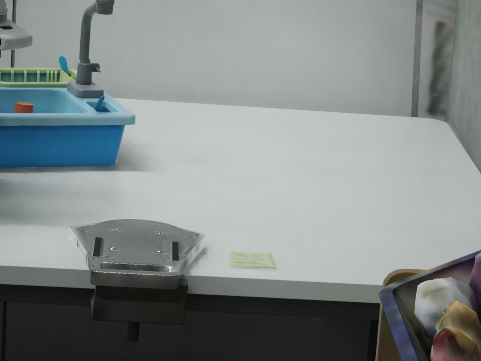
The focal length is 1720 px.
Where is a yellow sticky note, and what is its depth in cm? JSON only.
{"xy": [263, 261], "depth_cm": 251.8}
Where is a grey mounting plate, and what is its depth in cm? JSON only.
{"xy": [132, 259], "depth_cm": 241.5}
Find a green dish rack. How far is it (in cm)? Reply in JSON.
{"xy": [64, 81], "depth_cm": 324.9}
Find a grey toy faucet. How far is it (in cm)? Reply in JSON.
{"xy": [84, 83], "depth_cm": 311.4}
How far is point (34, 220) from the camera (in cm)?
264.1
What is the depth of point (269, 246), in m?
2.61
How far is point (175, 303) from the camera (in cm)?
239.4
